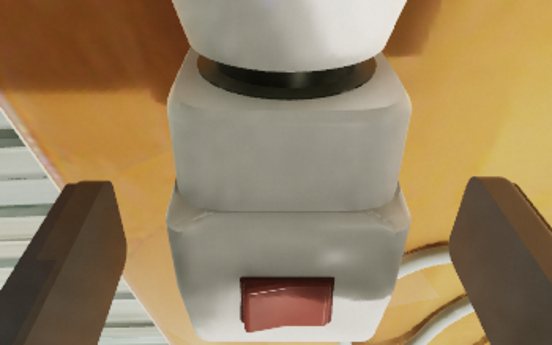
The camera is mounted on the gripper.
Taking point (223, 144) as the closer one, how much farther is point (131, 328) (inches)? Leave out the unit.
9.3

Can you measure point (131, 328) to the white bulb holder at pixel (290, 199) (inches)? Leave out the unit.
10.6

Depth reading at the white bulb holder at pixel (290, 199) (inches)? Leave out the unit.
2.6

